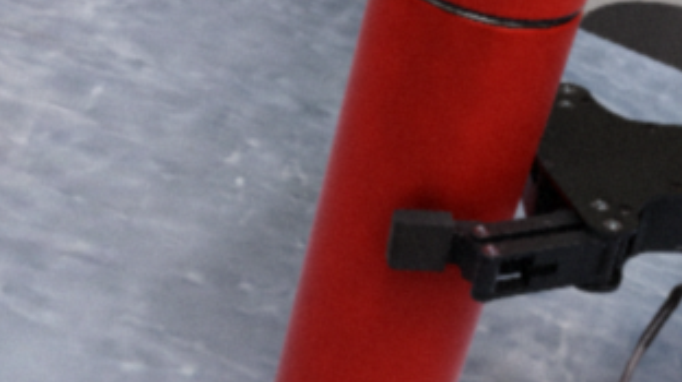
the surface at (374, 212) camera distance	426 mm
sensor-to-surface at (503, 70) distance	390 mm
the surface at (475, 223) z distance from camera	413 mm
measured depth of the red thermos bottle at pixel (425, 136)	405 mm
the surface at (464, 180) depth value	413 mm
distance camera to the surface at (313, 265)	459 mm
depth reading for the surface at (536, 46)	389 mm
